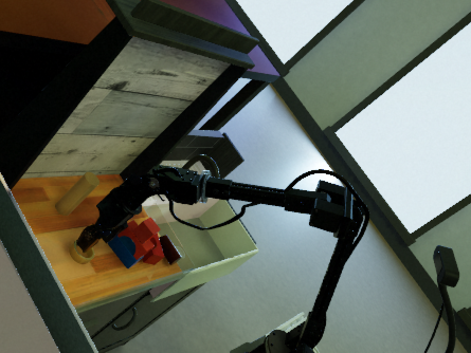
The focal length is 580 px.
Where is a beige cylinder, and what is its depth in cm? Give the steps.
Position in the image: (75, 197)
Edges: (58, 212), (95, 175)
Apparent span = sqrt((95 - 58)**2 + (212 - 175)**2) = 52 px
Actual span ~ 9.3 cm
Depth = focal length * actual span / apparent span = 580 * 9.3 / 52 = 103.7 cm
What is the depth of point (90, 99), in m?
0.89
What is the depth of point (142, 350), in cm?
173.4
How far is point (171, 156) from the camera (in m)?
1.39
